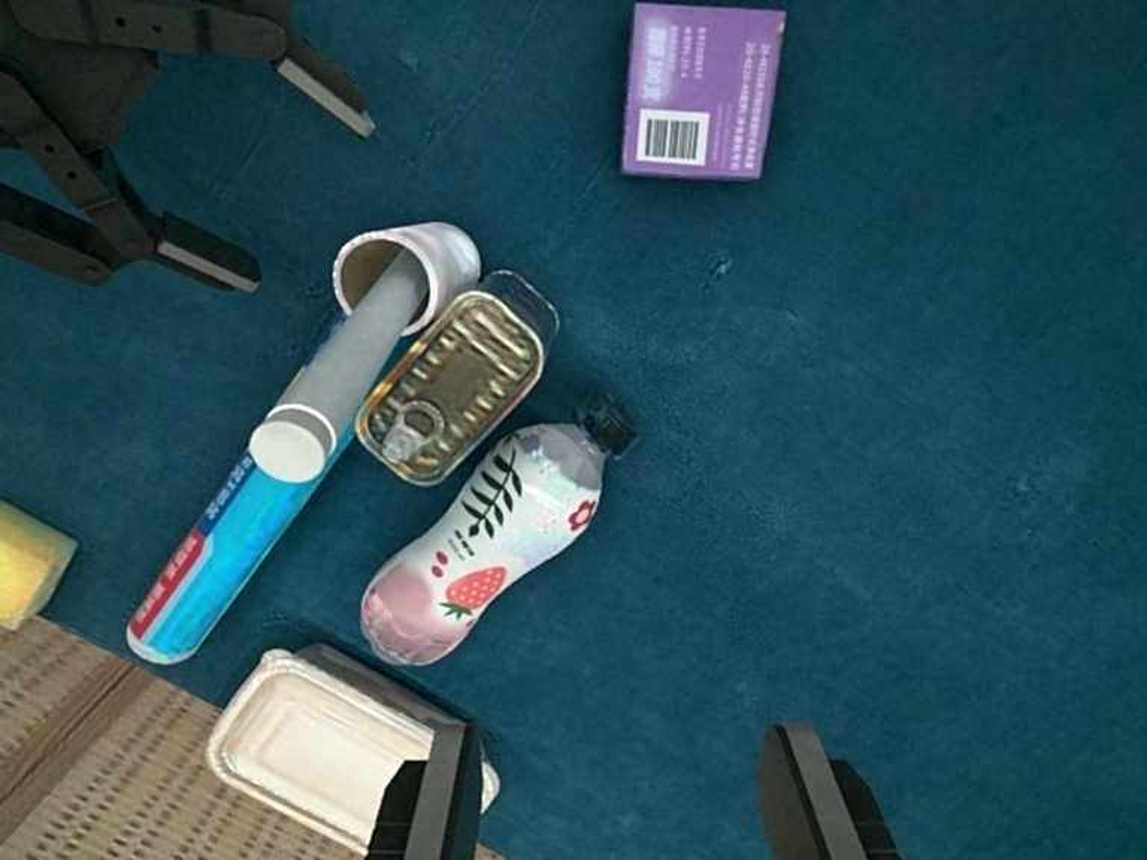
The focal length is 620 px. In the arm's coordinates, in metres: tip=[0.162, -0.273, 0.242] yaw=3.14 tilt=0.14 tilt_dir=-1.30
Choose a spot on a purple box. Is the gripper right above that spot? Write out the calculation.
Purple box: pixel (683, 114)
Where the gripper would land: (605, 372)
Error right in the image: about 0.035 m
Error up in the image: about 0.136 m
Image right, in the arm's axes = (cos(yaw), sin(yaw)) = (cos(3.14), sin(3.14)) = (-1.000, 0.002)
Image up, in the arm's axes = (-sin(yaw), cos(yaw)) = (-0.002, -1.000)
Move = error right * image right + error up * image up = 0.035 * (-1.000, 0.002) + 0.136 * (-0.002, -1.000) = (-0.035, -0.136) m
New position = tip + move = (0.162, -0.273) + (-0.035, -0.136) = (0.127, -0.409) m
Distance to move = sqrt((-0.035)^2 + (-0.136)^2) = 0.140 m
Lined up (within 0.02 m)? 0.140 >= 0.02, so no
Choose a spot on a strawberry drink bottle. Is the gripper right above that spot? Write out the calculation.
Strawberry drink bottle: pixel (541, 503)
Where the gripper would land: (605, 372)
Error right in the image: about -0.034 m
Error up in the image: about -0.054 m
Image right, in the arm's axes = (cos(yaw), sin(yaw)) = (cos(3.14), sin(3.14)) = (-1.000, 0.002)
Image up, in the arm's axes = (-sin(yaw), cos(yaw)) = (-0.002, -1.000)
Move = error right * image right + error up * image up = -0.034 * (-1.000, 0.002) + (-0.054) * (-0.002, -1.000) = (0.034, 0.054) m
New position = tip + move = (0.162, -0.273) + (0.034, 0.054) = (0.196, -0.219) m
Distance to move = sqrt(0.034^2 + 0.054^2) = 0.064 m
Lined up (within 0.02 m)? 0.064 >= 0.02, so no
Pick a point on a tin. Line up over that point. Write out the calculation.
Tin: pixel (545, 327)
Where the gripper would land: (605, 372)
Error right in the image: about -0.031 m
Error up in the image: about 0.037 m
Image right, in the arm's axes = (cos(yaw), sin(yaw)) = (cos(3.14), sin(3.14)) = (-1.000, 0.002)
Image up, in the arm's axes = (-sin(yaw), cos(yaw)) = (-0.002, -1.000)
Move = error right * image right + error up * image up = -0.031 * (-1.000, 0.002) + 0.037 * (-0.002, -1.000) = (0.031, -0.037) m
New position = tip + move = (0.162, -0.273) + (0.031, -0.037) = (0.193, -0.310) m
Distance to move = sqrt(0.031^2 + (-0.037)^2) = 0.048 m
Already lined up (within 0.02 m)? 0.048 >= 0.02, so no
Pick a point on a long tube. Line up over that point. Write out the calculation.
Long tube: pixel (338, 379)
Where the gripper would land: (605, 372)
Error right in the image: about -0.087 m
Error up in the image: about 0.043 m
Image right, in the arm's axes = (cos(yaw), sin(yaw)) = (cos(3.14), sin(3.14)) = (-1.000, 0.002)
Image up, in the arm's axes = (-sin(yaw), cos(yaw)) = (-0.002, -1.000)
Move = error right * image right + error up * image up = -0.087 * (-1.000, 0.002) + 0.043 * (-0.002, -1.000) = (0.087, -0.043) m
New position = tip + move = (0.162, -0.273) + (0.087, -0.043) = (0.249, -0.316) m
Distance to move = sqrt(0.087^2 + (-0.043)^2) = 0.097 m
Already lined up (within 0.02 m)? 0.097 >= 0.02, so no
